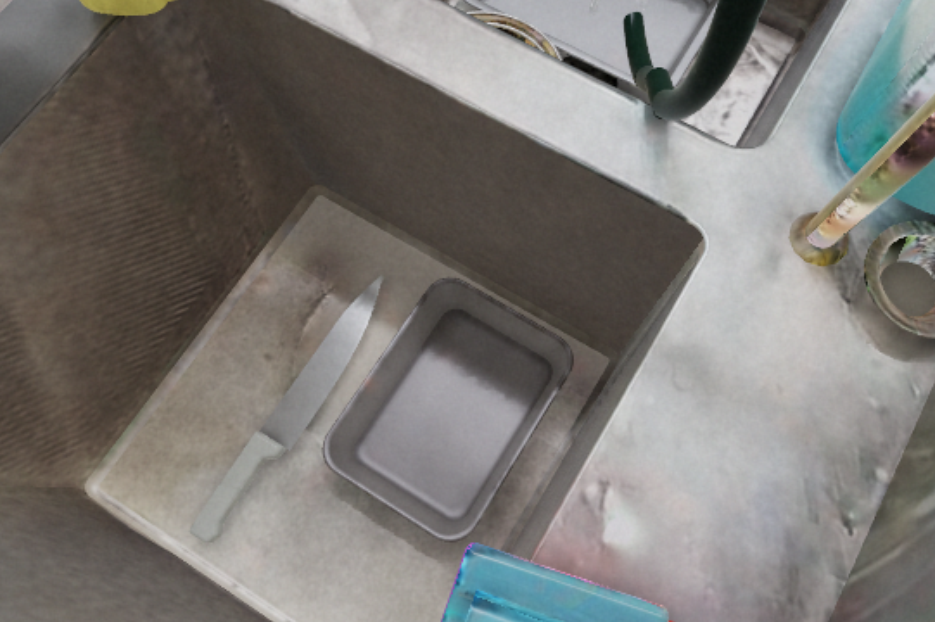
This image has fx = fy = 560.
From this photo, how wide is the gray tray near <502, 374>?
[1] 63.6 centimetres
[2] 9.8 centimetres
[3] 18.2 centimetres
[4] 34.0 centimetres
[3] 18.2 centimetres
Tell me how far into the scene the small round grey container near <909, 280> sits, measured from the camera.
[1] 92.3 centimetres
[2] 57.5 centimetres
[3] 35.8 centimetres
[3] 35.8 centimetres
